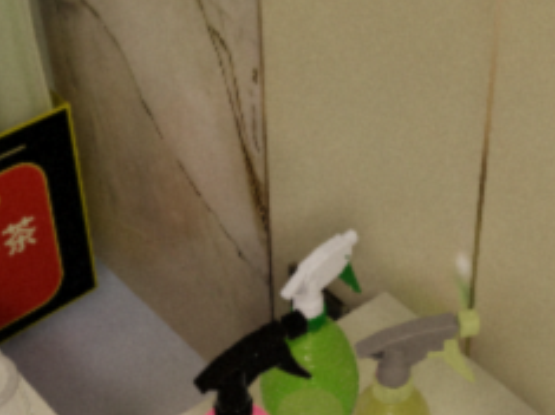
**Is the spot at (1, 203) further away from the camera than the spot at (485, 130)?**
Yep

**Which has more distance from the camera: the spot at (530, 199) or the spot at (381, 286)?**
The spot at (381, 286)

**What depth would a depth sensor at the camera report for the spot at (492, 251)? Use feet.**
3.9 ft

